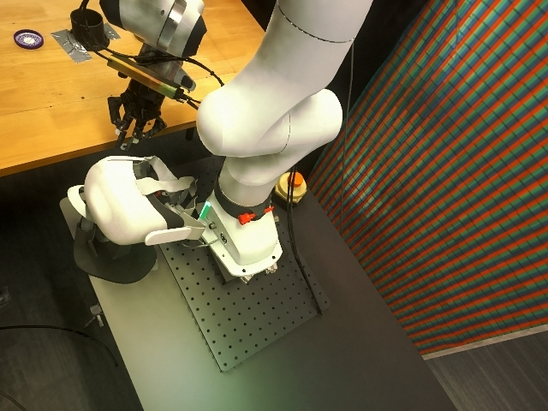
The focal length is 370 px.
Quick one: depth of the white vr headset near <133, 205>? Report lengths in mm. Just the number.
646
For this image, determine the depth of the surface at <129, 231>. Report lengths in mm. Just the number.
643
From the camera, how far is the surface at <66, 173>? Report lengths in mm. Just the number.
1769
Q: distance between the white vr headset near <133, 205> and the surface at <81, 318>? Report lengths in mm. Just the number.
1087
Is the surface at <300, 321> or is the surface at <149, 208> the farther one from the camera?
surface at <300, 321>
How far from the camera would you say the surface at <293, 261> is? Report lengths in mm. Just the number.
931
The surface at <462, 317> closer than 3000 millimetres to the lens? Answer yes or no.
Yes
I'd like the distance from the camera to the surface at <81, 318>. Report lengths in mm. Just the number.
1493
